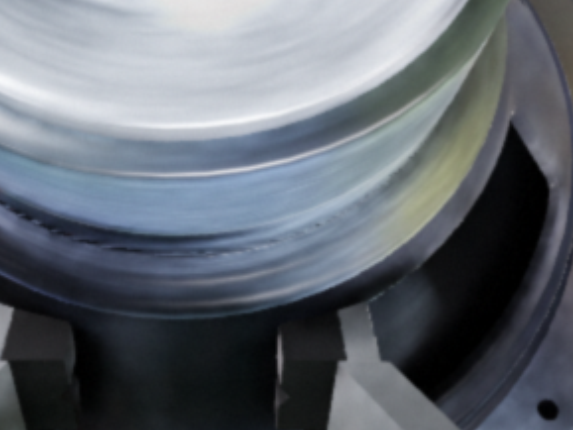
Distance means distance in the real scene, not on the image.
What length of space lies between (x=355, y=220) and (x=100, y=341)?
1.73 inches

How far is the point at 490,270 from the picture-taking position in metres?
0.154

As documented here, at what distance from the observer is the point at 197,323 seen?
11.2cm

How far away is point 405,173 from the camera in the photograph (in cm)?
11.9

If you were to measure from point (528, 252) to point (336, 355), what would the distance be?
6.9 cm

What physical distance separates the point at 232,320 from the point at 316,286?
1.4 cm

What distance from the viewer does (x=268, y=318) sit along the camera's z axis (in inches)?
4.49

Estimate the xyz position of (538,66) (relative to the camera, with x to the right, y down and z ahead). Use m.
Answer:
(0.051, -0.030, 0.154)

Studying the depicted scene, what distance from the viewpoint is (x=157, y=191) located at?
86mm

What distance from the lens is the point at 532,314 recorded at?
0.151 meters

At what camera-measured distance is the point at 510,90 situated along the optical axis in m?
0.136

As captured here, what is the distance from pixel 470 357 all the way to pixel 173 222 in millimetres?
72

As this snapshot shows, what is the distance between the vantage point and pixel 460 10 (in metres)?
0.095

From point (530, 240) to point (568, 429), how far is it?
38mm

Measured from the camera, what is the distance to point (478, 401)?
0.475ft

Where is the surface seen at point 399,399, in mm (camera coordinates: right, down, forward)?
(15, 25, 105)

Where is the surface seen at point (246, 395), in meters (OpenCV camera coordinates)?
(-0.007, 0.029, 0.121)
